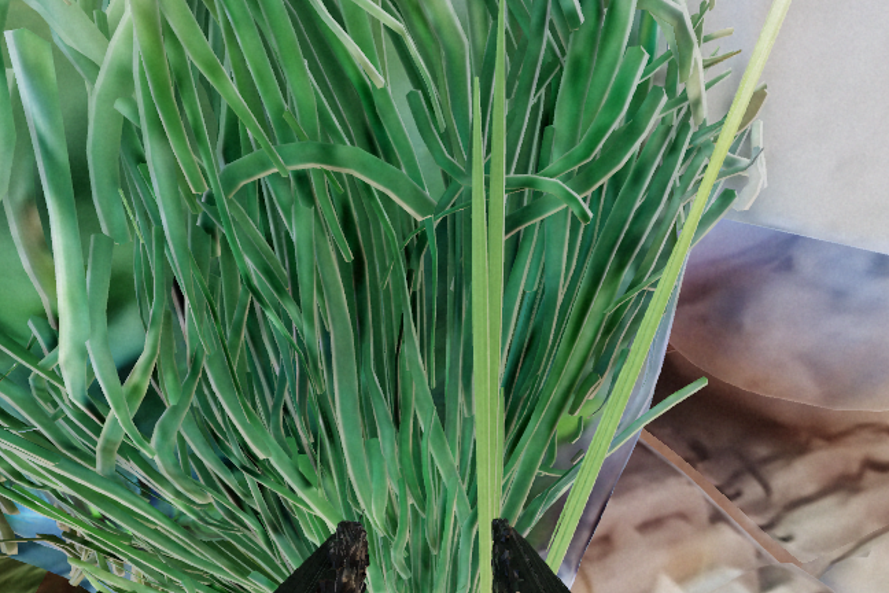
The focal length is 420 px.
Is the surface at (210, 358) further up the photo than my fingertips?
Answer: Yes
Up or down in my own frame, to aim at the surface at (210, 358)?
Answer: Up
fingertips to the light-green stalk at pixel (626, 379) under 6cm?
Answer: No
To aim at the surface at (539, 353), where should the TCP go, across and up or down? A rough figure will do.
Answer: Right: 4cm, up: 1cm
